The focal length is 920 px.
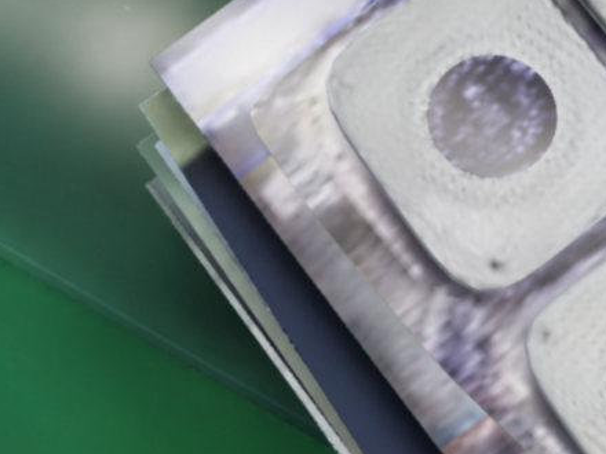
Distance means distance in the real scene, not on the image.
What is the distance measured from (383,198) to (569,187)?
27 mm

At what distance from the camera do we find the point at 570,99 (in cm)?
14.2

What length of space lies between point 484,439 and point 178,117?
72mm

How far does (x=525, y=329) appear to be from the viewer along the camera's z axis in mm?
148

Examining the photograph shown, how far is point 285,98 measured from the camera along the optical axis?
0.484 ft

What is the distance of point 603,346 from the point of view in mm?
140

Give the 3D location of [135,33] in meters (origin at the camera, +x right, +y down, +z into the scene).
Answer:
(-0.053, -0.061, 0.289)

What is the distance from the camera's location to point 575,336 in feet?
0.46

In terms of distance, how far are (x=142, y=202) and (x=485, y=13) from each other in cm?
16.6

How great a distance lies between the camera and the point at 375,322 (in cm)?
14.7

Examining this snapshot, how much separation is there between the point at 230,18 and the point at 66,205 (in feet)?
0.50

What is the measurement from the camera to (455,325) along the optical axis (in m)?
0.15

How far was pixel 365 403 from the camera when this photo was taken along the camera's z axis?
15.7 centimetres

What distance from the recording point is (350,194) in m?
0.15

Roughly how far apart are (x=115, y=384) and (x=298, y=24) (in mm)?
169

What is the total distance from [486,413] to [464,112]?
0.153ft

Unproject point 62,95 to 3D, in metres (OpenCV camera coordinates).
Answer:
(-0.076, -0.042, 0.286)

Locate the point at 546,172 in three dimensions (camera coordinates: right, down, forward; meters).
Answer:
(0.036, -0.008, 0.141)
